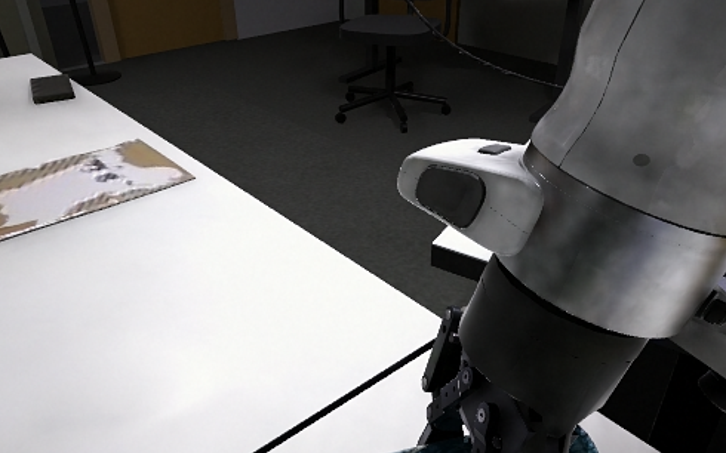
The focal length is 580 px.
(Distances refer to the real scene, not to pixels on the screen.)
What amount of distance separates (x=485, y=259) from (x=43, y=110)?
95.8cm

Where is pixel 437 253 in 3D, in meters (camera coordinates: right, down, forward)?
(0.087, 0.032, 0.679)

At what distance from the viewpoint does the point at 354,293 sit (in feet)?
2.02

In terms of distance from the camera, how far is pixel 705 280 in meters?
0.21

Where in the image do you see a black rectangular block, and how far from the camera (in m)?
[39, 88], 1.229 m

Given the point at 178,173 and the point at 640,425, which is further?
the point at 640,425

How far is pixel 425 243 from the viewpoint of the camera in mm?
2083

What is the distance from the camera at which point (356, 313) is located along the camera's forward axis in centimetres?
58.8

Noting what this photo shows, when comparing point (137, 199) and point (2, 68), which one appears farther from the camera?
point (2, 68)

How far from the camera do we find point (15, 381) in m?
0.51

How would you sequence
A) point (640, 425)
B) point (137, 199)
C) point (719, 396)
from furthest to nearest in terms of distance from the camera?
1. point (640, 425)
2. point (137, 199)
3. point (719, 396)

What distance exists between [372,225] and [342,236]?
0.13 m

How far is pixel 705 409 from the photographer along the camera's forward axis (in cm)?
68.2

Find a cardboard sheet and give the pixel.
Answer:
(39, 207)

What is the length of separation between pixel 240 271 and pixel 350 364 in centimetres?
19.6

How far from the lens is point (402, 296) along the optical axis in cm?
61.0

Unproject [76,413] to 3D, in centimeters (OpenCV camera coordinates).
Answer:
(-24.0, 15.7, 47.5)

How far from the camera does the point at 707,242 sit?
0.648 ft

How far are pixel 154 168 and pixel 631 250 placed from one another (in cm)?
81.2
